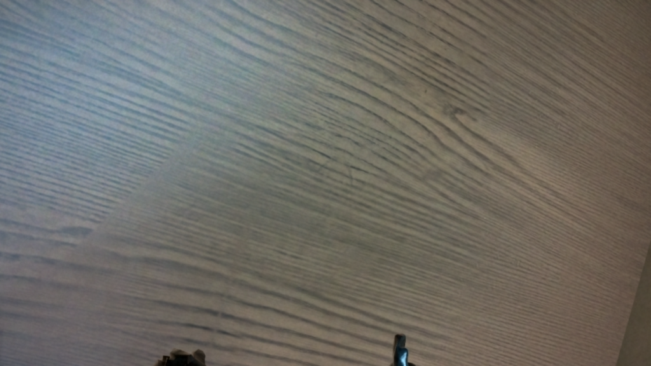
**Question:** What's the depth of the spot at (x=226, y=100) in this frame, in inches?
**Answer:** 13.0 inches from the camera.

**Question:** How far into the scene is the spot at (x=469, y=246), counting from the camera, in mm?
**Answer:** Around 413 millimetres.

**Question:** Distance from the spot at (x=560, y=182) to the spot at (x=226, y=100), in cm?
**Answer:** Roughly 29.0 centimetres in a straight line.

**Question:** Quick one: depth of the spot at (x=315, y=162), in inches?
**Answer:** I'd say 14.1 inches.

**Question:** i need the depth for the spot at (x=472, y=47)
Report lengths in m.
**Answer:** Approximately 0.407 metres.

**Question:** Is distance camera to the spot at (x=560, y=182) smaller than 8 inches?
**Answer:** No

